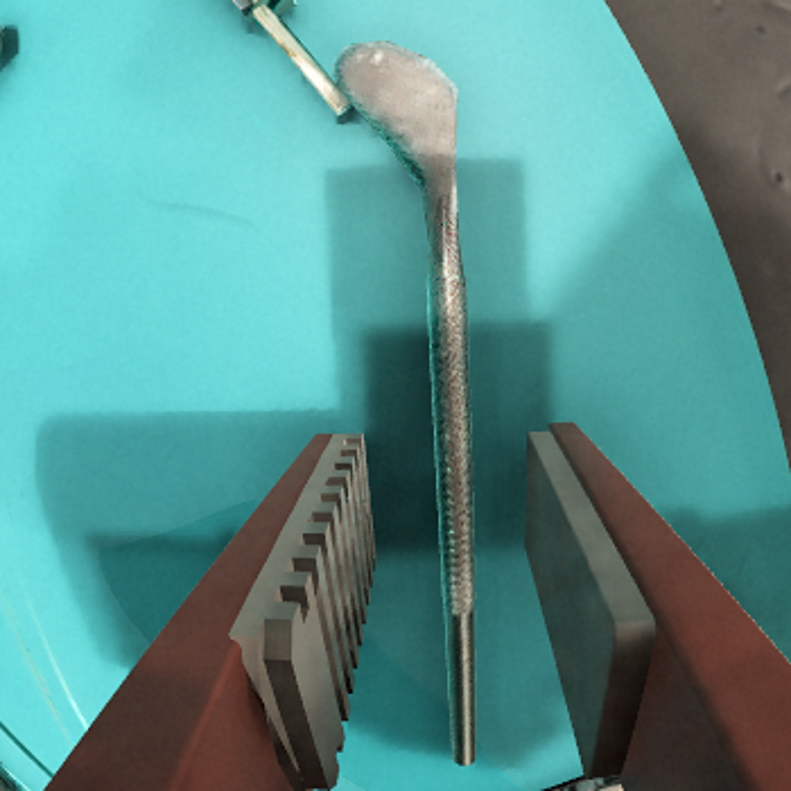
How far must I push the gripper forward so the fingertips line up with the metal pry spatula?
0.8cm

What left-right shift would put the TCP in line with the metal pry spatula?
0.5cm left

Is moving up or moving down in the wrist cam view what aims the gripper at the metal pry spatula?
Up

